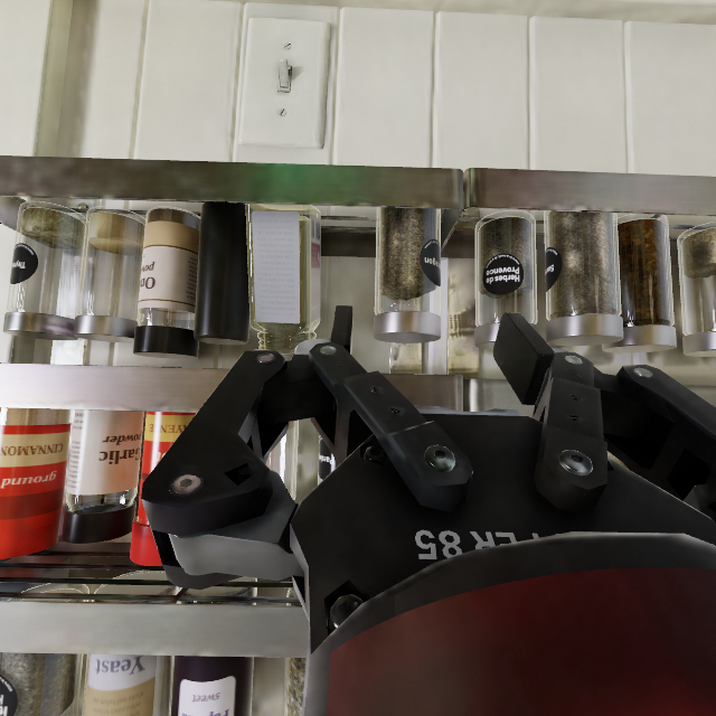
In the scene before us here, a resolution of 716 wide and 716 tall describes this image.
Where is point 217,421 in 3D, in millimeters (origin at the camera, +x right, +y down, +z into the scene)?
(-33, 15, 89)

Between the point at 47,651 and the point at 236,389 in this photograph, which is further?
the point at 47,651

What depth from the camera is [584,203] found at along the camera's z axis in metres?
0.230

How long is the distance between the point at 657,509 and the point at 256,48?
0.413m

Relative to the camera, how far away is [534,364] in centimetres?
13.3

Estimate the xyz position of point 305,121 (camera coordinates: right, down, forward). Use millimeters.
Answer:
(-43, -198, 321)

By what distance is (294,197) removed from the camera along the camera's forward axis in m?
0.228

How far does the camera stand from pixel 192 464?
0.254 feet

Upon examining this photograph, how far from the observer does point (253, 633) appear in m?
0.203

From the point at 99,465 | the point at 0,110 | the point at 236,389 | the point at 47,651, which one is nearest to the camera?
the point at 236,389

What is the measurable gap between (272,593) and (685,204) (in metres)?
0.380

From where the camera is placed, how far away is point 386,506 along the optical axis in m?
0.074

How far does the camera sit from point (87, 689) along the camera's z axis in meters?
0.217

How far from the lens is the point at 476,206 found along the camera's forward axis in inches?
9.03

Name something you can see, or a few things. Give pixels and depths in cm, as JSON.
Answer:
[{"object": "spice jar", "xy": [580, 322], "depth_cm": 22.8}, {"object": "garlic powder bottle", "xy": [111, 469], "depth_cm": 25.3}]

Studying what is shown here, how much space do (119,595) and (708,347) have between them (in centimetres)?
41.0

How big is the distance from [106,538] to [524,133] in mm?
439

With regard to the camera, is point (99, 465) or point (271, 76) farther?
point (271, 76)
